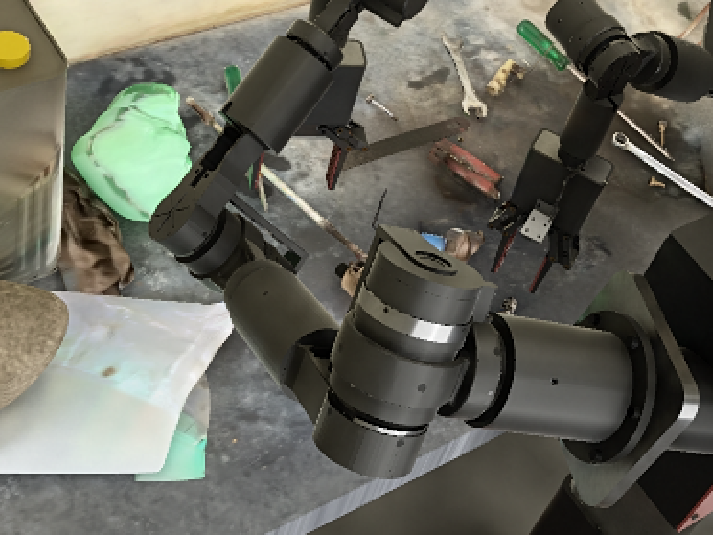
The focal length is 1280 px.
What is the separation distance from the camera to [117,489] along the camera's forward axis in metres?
1.415

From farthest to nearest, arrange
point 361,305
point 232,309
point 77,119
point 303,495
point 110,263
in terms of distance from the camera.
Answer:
1. point 77,119
2. point 110,263
3. point 303,495
4. point 232,309
5. point 361,305

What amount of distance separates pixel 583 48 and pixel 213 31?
0.729 m

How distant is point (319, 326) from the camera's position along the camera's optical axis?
1073mm

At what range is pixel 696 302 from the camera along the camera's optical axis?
1067 mm

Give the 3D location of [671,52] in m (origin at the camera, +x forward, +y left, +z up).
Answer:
(1.429, -0.358, 0.244)

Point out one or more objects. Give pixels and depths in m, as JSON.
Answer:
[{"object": "long screwdriver", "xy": [531, 35], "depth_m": 1.999}, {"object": "brown rag", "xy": [89, 246], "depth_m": 1.581}, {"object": "white plastic pouch", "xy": [114, 355], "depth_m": 1.487}, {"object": "green plastic bag", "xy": [135, 140], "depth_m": 1.572}]

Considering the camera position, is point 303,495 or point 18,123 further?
point 303,495

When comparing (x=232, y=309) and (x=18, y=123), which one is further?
(x=18, y=123)

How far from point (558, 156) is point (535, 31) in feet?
2.006

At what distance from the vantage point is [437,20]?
201.2 centimetres

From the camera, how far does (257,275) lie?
3.798ft

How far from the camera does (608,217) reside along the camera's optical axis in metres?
1.818

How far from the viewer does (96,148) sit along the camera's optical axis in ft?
5.206

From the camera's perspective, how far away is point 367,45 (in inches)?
76.47

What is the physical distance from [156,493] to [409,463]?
20.35 inches

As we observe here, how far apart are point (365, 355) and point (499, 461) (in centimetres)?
152.2

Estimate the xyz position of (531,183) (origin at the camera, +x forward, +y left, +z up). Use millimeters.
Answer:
(1477, -204, 98)
